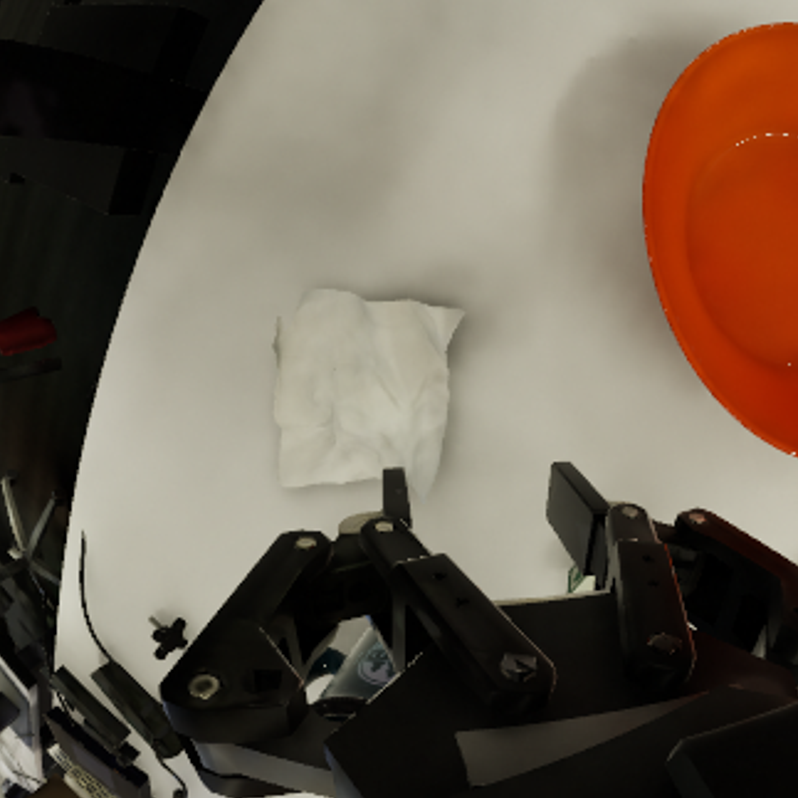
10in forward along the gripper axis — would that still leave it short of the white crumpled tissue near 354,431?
no

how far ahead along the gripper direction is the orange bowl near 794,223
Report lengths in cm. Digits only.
4.1

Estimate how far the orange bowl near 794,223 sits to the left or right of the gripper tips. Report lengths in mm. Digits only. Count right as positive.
164

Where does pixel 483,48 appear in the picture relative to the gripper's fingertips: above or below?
above

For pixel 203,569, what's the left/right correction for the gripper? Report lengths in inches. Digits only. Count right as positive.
-6.6

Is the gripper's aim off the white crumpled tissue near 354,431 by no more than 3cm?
no

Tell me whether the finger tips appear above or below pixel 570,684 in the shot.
above

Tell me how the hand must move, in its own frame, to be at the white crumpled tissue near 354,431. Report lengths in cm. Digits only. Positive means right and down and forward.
(-4.5, 1.8, 11.7)

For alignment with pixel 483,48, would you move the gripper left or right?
right

